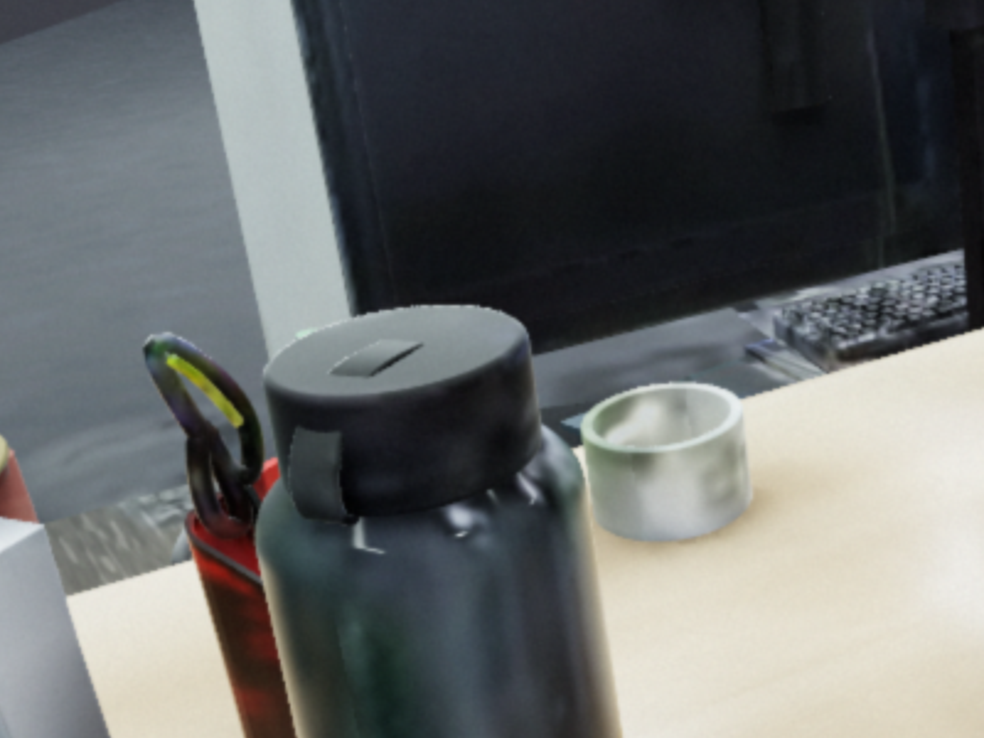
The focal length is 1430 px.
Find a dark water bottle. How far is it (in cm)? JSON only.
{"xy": [451, 515], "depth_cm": 34.7}
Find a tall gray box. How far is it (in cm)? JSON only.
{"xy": [18, 677], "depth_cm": 40.4}
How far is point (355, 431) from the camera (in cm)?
33.9
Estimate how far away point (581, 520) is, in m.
0.37
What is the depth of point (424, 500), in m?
0.34
